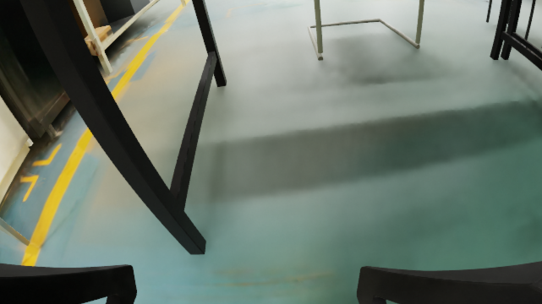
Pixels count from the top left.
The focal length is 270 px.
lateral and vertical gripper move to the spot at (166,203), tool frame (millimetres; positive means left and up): +144, -60
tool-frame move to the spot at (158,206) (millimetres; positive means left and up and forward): +157, -64, +339
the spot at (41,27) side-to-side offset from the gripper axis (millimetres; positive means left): +226
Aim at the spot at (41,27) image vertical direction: up
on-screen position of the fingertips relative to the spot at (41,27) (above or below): below
